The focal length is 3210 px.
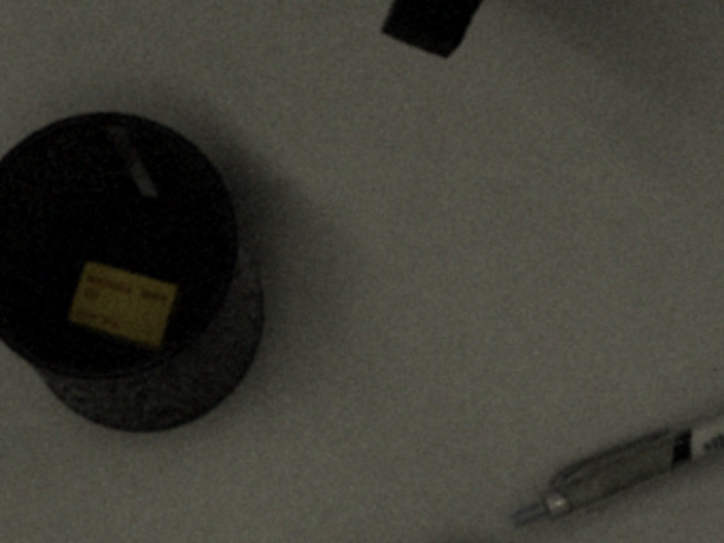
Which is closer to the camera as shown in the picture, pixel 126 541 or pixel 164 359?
pixel 164 359

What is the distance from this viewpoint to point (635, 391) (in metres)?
1.048

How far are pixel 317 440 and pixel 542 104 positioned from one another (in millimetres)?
135

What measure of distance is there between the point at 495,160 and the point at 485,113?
1.6cm

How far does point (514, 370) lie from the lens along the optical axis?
1052 millimetres

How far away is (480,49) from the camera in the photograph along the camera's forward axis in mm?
1076

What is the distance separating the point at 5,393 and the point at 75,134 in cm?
11.7

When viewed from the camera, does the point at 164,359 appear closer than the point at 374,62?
Yes

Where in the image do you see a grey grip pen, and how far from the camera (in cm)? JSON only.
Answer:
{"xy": [691, 446], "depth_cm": 103.1}

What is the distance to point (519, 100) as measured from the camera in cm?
107.1

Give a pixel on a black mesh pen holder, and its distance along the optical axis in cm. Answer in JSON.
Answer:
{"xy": [136, 234], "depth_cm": 106.6}

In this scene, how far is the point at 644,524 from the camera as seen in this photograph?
1.038 metres

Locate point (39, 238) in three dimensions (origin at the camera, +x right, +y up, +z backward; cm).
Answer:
(-10.6, 1.1, -104.9)

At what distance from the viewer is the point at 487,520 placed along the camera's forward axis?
104.1 centimetres

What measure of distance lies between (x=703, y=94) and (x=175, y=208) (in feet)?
0.589

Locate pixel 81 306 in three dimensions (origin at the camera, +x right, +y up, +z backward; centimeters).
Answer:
(-9.2, -1.2, -104.9)

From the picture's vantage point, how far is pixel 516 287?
105.8 cm

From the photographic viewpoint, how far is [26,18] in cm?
108.9
